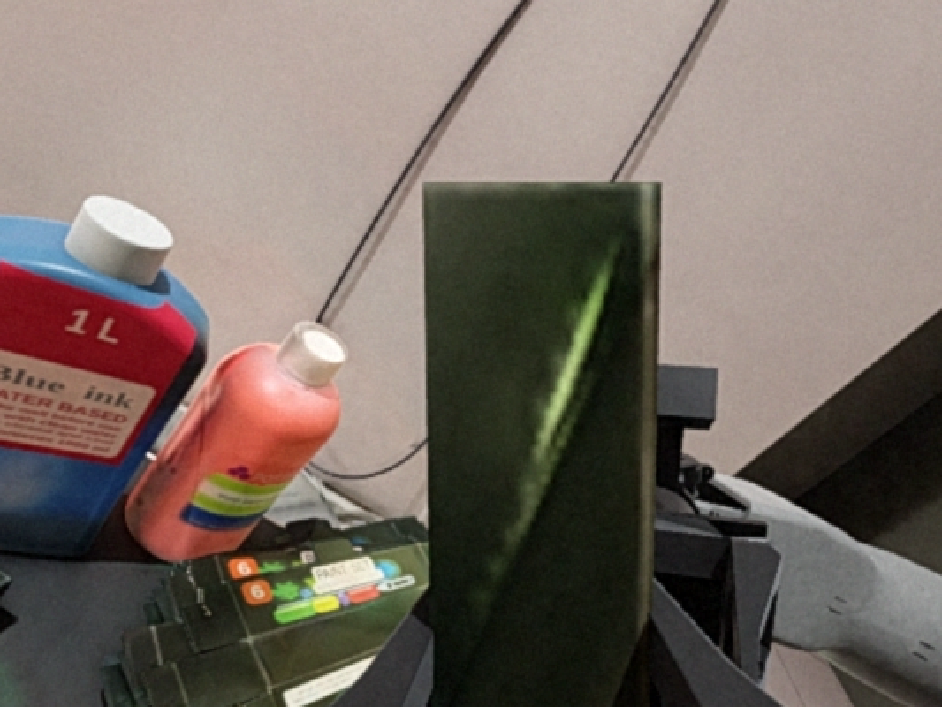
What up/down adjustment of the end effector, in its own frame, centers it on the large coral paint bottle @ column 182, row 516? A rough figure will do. Down 0.14 metres
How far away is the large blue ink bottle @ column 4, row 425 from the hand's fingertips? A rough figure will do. 0.29 metres
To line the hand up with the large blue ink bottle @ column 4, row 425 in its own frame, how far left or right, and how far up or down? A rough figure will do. Left 0.25 metres, down 0.05 metres
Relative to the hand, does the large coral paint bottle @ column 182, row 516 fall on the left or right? Left
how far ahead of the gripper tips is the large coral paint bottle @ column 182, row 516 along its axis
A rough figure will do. 0.19 metres
